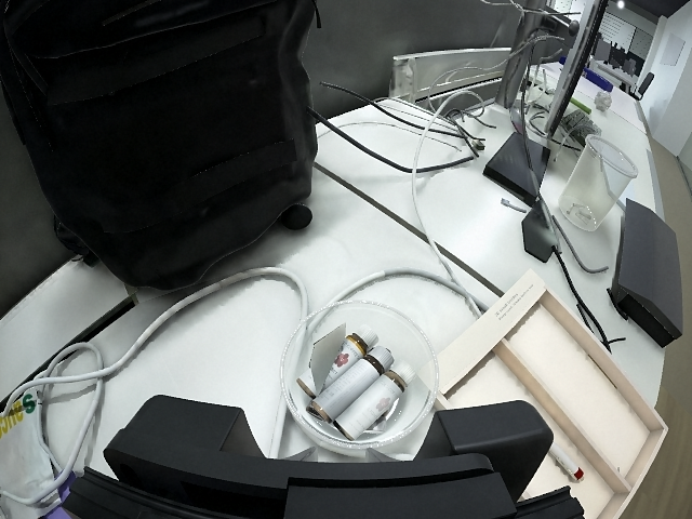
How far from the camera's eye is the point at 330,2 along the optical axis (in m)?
0.416

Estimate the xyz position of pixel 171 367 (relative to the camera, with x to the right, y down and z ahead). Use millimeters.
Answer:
(-182, 112, 272)

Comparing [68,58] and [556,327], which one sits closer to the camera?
[68,58]

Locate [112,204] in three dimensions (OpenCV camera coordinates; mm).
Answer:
(-232, -54, 242)

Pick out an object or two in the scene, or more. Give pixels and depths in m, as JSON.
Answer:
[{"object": "clear container", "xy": [586, 201], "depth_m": 0.391}, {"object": "dark grey box", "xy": [657, 277], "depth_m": 0.300}, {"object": "white cable", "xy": [303, 316], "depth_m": 0.292}, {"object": "long black box", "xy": [665, 336], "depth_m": 0.271}, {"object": "small bottle", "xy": [346, 358], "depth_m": 0.244}]

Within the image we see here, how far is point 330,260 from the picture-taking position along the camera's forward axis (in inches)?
14.45

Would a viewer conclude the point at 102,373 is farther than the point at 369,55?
No

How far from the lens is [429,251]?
0.382 meters

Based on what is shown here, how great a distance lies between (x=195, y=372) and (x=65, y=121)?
28.4cm

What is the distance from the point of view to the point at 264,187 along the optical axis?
1.103 feet

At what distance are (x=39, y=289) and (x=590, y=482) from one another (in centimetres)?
76.4

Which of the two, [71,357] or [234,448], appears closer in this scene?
[234,448]

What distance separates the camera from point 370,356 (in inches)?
9.91

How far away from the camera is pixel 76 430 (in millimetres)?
207

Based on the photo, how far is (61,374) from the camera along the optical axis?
0.242m

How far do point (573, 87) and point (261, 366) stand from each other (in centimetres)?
62.7

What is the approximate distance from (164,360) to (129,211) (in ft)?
0.519

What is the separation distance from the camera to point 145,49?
0.180 metres
